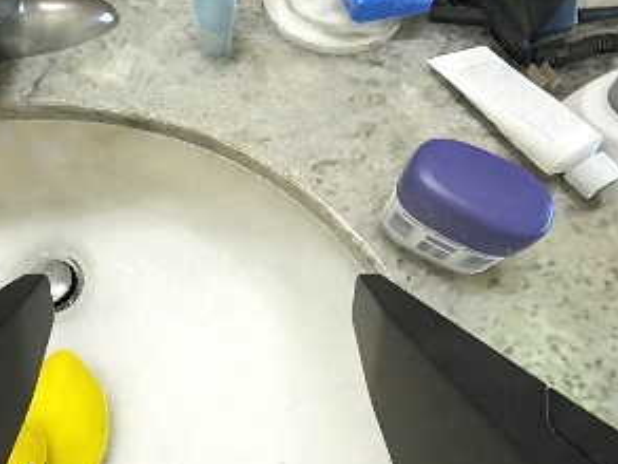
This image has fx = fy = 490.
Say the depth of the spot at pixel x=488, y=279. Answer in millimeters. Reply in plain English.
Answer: Roughly 259 mm from the viewpoint.
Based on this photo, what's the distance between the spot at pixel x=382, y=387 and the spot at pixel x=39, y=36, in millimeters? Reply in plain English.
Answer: It's about 282 mm.
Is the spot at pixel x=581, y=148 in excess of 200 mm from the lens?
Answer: Yes
